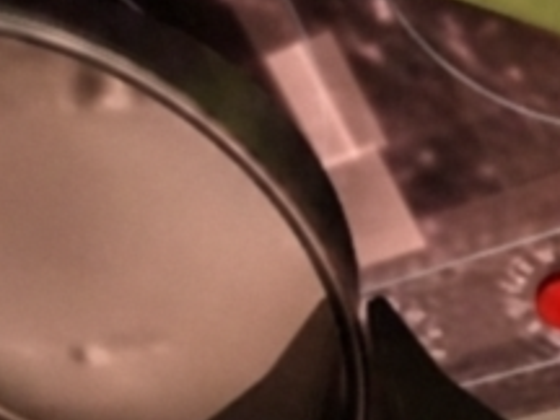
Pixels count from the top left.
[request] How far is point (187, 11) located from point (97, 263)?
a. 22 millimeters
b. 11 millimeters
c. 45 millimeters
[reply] c.
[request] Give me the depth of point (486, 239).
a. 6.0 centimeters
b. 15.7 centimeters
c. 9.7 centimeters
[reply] b.
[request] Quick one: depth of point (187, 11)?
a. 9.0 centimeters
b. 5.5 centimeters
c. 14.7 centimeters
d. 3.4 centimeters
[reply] c.
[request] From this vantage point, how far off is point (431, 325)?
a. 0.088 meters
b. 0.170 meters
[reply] b.
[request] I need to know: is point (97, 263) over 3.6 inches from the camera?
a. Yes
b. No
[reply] a.
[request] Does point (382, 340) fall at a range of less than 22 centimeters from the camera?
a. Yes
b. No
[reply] a.
